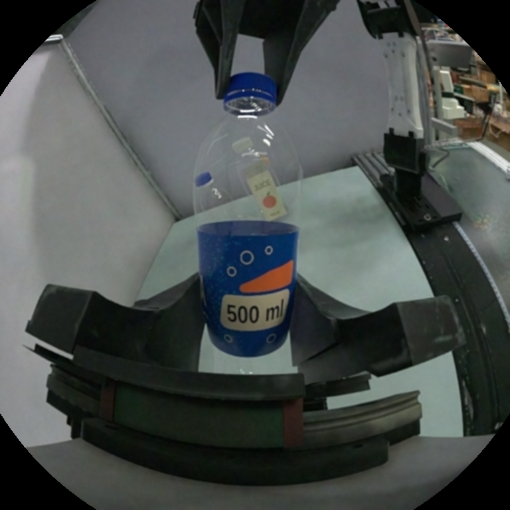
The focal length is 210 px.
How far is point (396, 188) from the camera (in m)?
0.348
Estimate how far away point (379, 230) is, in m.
0.361
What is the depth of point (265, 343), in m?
0.110
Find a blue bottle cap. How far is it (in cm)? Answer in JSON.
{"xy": [245, 82], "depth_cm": 8.1}
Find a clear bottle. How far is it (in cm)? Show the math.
Pixel: (250, 315)
Edge pixels: (196, 231), (299, 231)
Size in pixels = 299 - 196 = 103 px
Actual size ~ 5.2 cm
Depth = focal length * actual size / size in pixels = 210 * 5.2 / 103 = 10.6 cm
